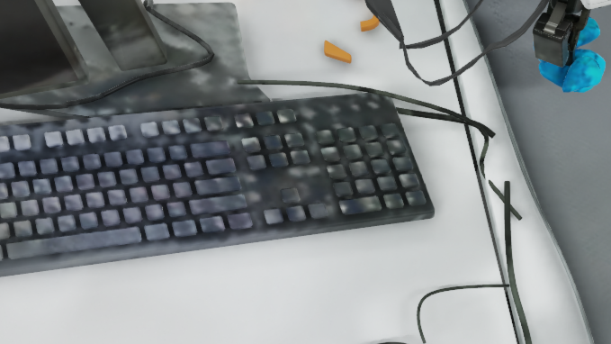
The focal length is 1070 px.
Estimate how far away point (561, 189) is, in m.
1.037
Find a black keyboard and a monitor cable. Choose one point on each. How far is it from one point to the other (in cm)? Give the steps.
Black keyboard: at (137, 202), depth ≈ 103.4 cm
Monitor cable: at (149, 1), depth ≈ 106.8 cm
Difference across the image ≈ 19.7 cm
Depth difference = 106.8 - 103.4 = 3.4 cm
Distance = √(difference across the image² + depth difference²) = √(19.7² + 3.4²) = 20.0 cm
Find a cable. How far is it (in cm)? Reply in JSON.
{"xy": [327, 85], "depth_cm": 105.4}
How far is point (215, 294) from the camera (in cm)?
101.7
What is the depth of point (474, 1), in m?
1.134
